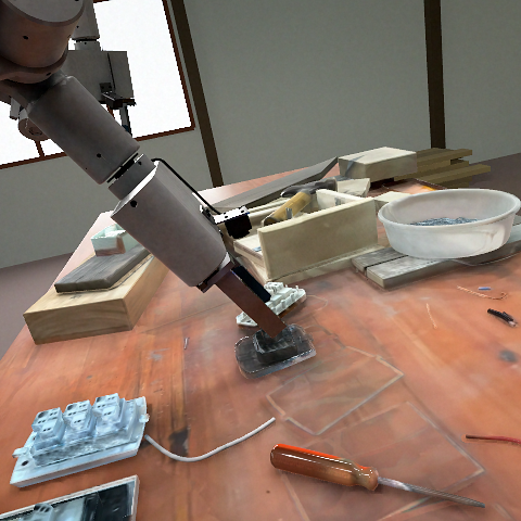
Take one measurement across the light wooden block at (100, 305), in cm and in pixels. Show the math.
Actual span ≈ 19.7 cm
Edge pixels: (29, 330), (159, 286)
Span in pixels = √((159 - 29)² + (330 - 286)²) = 137 px
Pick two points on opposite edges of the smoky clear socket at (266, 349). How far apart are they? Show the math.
Actual span ≈ 8.9 cm
Edge pixels: (236, 361), (311, 334)
Span in pixels = √((311 - 236)² + (361 - 334)²) = 80 px
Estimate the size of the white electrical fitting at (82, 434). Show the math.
Actual span ≈ 12.2 cm
Edge pixels: (12, 454), (148, 417)
Span in pixels = √((148 - 12)² + (454 - 417)²) = 141 px
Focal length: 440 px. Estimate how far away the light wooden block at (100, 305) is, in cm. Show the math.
Distance from the camera = focal length × actual span / span in pixels = 440 × 19.7 / 137 = 63.3 cm
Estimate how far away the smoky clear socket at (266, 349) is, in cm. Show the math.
Distance from the camera = focal length × actual span / span in pixels = 440 × 8.9 / 80 = 49.0 cm
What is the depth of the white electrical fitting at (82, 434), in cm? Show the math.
Distance from the camera = focal length × actual span / span in pixels = 440 × 12.2 / 141 = 38.1 cm
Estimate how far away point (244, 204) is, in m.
0.846
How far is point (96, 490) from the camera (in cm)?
34.4
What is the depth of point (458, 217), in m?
0.710
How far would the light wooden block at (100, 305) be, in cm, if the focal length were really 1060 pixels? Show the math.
Distance from the camera = focal length × actual span / span in pixels = 1060 × 19.7 / 137 = 152.4 cm
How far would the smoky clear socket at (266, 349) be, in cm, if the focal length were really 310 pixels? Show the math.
Distance from the camera = focal length × actual span / span in pixels = 310 × 8.9 / 80 = 34.5 cm
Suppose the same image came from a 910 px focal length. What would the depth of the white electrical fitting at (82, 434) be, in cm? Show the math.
Distance from the camera = focal length × actual span / span in pixels = 910 × 12.2 / 141 = 78.7 cm
